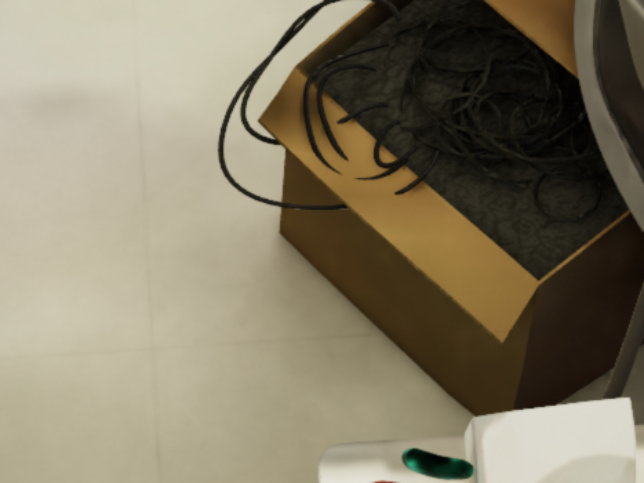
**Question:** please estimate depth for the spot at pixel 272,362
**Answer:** ~4.71 m

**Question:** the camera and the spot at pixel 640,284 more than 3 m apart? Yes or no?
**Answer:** yes

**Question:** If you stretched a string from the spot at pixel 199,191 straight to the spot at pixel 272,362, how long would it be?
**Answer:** ~0.26 m

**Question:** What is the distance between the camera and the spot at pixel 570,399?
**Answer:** ~4.68 m

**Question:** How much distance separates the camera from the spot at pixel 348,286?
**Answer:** ~4.73 m

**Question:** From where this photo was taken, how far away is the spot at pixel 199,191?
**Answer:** ~4.84 m

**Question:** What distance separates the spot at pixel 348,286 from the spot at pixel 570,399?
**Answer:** ~0.30 m

